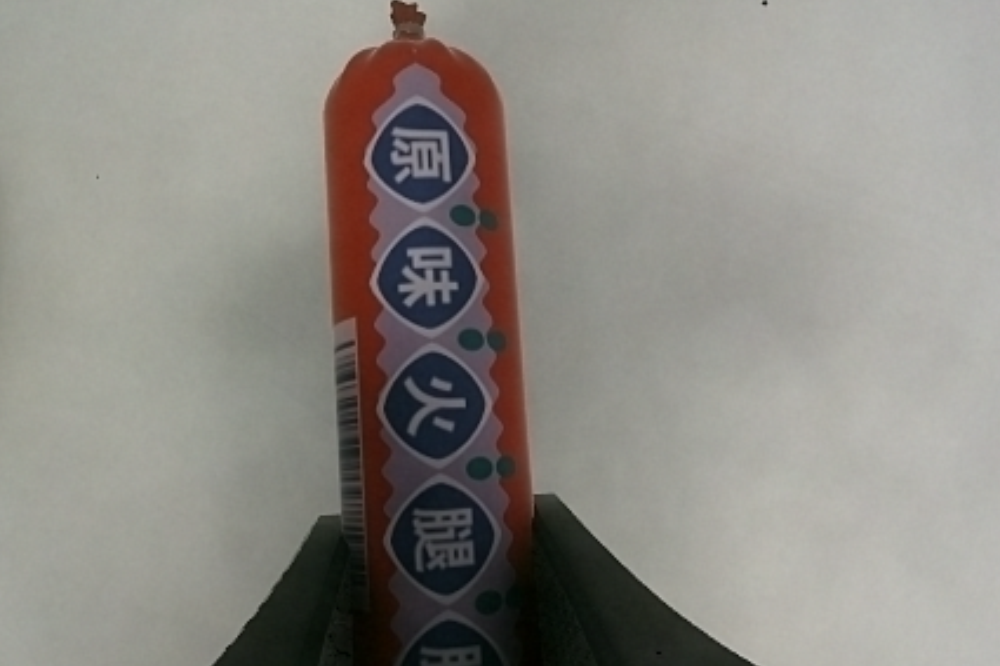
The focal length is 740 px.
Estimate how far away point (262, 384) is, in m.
0.202
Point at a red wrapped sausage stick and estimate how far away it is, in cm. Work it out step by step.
Pixel: (436, 257)
Edges: (343, 535), (531, 523)
Apparent size = sqrt((531 - 343)^2 + (535 - 523)^2) = 188 px
True size: about 2.5 cm
Depth = focal length * true size / apparent size = 740 * 2.5 / 188 = 9.8 cm
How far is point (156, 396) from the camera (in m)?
0.204
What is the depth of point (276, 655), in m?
0.077
